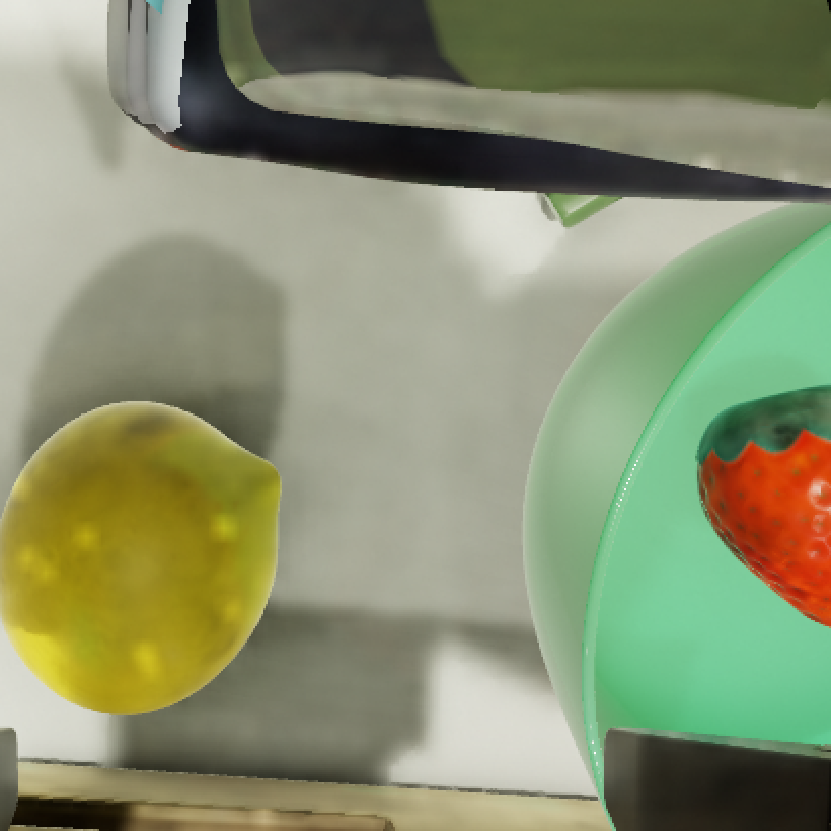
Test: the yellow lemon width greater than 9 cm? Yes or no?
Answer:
no
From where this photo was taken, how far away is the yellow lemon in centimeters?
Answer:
19.4 cm, roughly.
